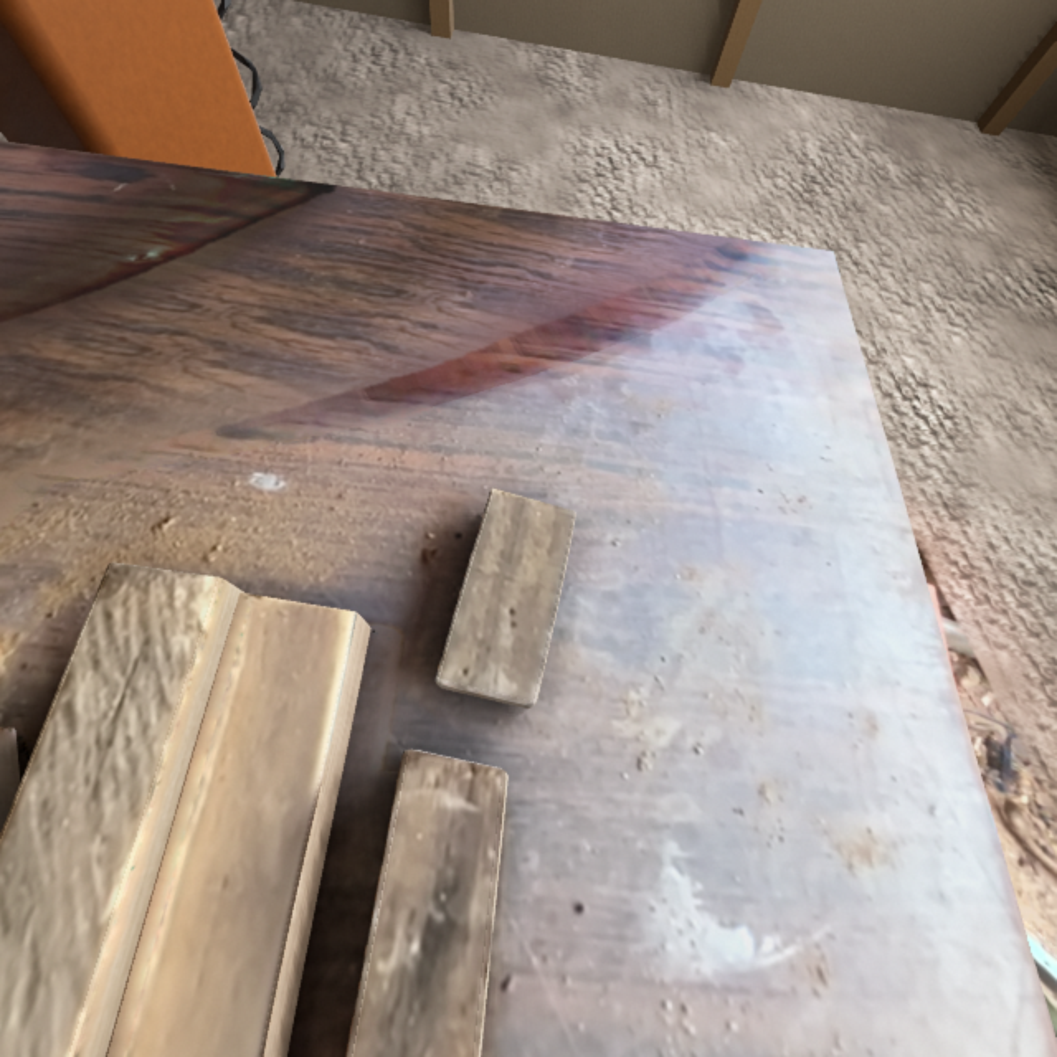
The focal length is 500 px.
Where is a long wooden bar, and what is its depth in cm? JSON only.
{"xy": [425, 986], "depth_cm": 7.9}
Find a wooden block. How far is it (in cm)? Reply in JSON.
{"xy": [524, 557], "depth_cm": 11.4}
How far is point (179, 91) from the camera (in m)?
0.362
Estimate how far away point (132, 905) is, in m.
0.078
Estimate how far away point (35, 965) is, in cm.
7.2
